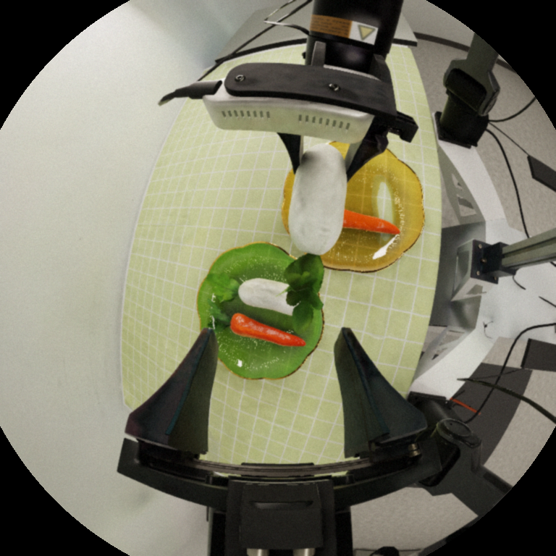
Q: Which of the orange carrot at pixel (275,334) and the white radish at pixel (308,205) is the camera farther from?
A: The orange carrot.
Q: Of pixel (312,260) and pixel (173,344), which lies nearer to the camera?
A: Pixel (312,260).
Q: Report the depth value at pixel (381,429).
A: 6.0 cm.
Q: From the white radish at pixel (308,205), how far is the orange carrot at pixel (275,334)?
A: 24.8 cm.
Q: is pixel (322,47) closer than 3 cm to the camera
(yes/no)
A: No.
Q: Report the depth value at pixel (111,392).
A: 53.2 cm.
